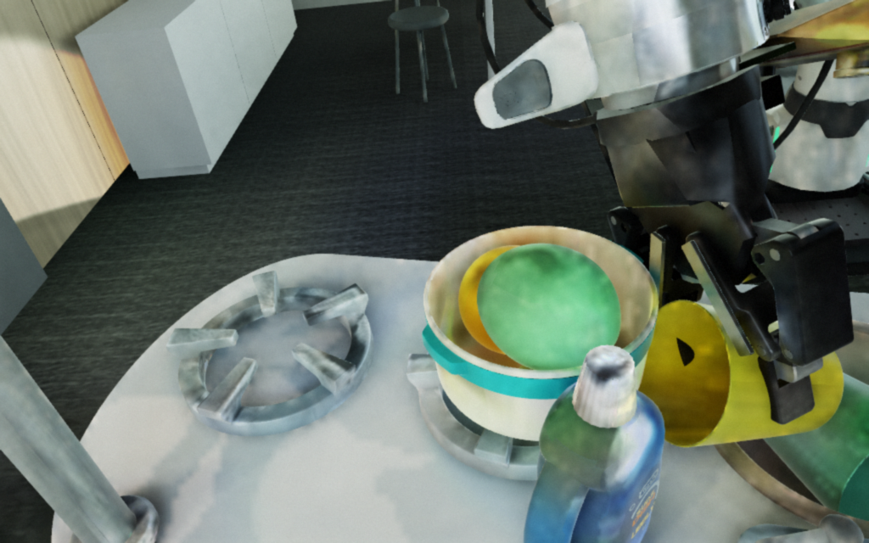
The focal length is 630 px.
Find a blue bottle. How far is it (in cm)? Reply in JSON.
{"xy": [602, 490], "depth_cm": 24.5}
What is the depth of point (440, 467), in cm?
35.5
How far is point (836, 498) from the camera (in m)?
0.33
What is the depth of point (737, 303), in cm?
29.1
